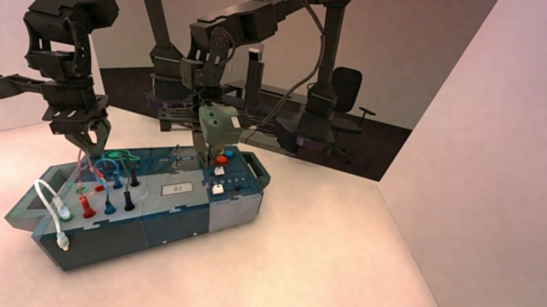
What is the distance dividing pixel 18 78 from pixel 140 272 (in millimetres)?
350

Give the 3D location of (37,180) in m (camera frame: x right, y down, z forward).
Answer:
(-0.258, 0.030, 0.188)

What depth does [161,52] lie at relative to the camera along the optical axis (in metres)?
0.60

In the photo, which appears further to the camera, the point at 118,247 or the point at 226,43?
the point at 118,247

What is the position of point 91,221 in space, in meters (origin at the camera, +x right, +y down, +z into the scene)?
(-0.258, 0.097, 0.244)

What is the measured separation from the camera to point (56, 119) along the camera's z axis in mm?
252

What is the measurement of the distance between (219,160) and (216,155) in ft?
0.27

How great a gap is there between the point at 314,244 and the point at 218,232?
8.22 inches

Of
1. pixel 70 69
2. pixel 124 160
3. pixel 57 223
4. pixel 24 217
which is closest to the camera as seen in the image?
pixel 57 223

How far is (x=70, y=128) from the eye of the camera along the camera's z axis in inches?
10.38

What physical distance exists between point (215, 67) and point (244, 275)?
13.32 inches

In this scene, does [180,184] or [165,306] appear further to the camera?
[180,184]

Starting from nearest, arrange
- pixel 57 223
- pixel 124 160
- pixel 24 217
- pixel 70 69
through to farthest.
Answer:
1. pixel 57 223
2. pixel 24 217
3. pixel 70 69
4. pixel 124 160

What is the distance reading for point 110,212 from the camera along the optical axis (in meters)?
0.26

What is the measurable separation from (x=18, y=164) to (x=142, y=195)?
37.8cm

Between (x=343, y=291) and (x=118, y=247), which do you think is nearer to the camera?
(x=118, y=247)

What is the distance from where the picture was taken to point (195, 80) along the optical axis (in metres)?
0.24

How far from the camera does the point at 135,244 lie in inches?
11.02

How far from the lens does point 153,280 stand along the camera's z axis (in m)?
0.27

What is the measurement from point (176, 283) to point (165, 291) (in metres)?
0.01

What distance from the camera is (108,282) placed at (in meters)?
0.25

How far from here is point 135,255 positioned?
29.0 centimetres

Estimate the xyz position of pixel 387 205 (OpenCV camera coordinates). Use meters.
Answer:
(0.358, 0.166, 0.542)
